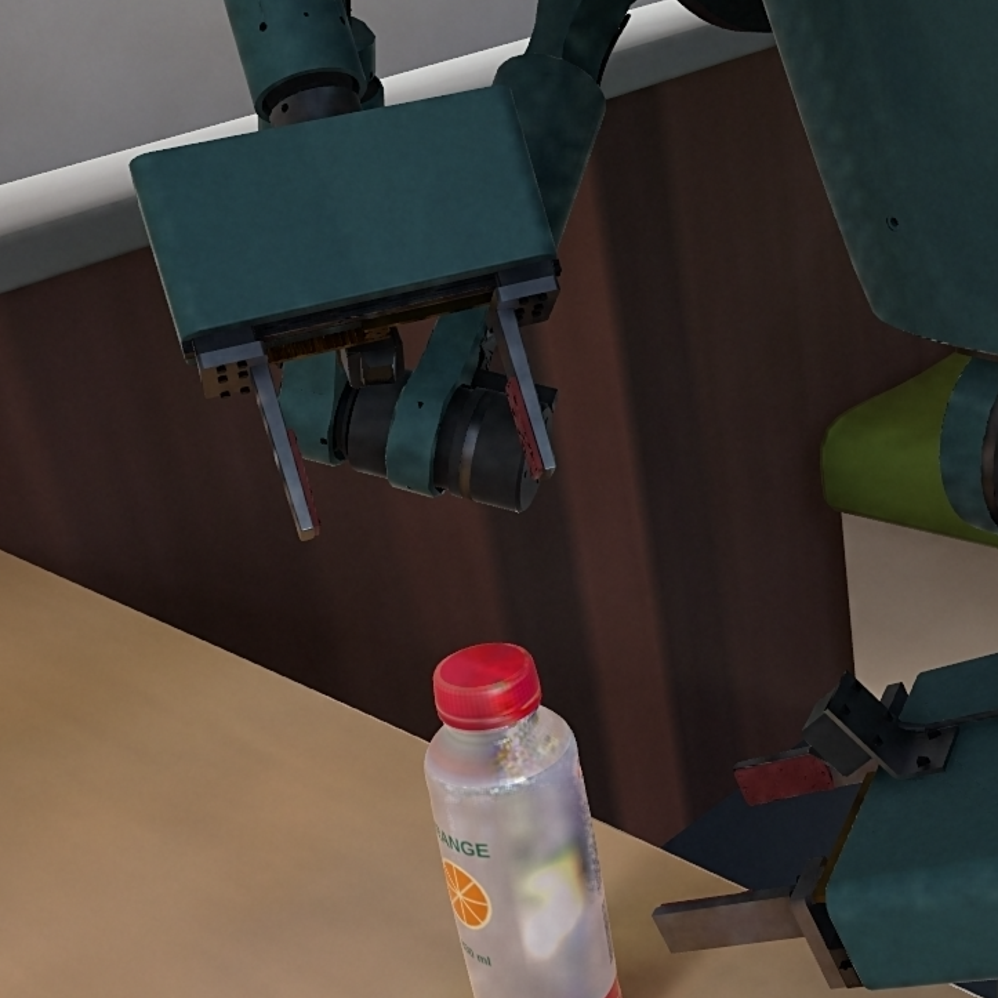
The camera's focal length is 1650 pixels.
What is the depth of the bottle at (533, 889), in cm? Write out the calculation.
Actual size: about 6.1 cm
Endpoints: (452, 906), (601, 876)
Size in the image = sqrt((601 - 452)^2 + (906 - 876)^2) = 152 px
Distance = focal length * actual size / size in the image = 1650 * 6.1 / 152 = 66.2 cm
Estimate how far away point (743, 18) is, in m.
0.801
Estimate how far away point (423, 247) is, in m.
0.646
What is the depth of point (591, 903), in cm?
67.0
